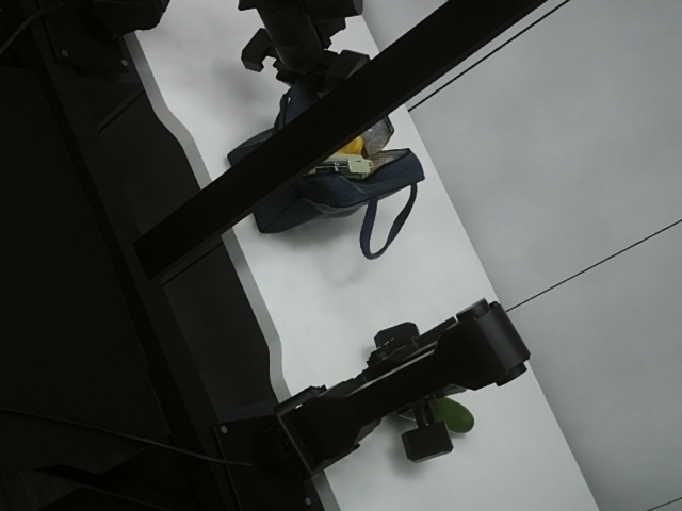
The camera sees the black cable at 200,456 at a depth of 1.22 m.
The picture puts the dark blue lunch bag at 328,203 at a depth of 1.46 m.
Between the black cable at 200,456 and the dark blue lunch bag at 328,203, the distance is 0.40 m.
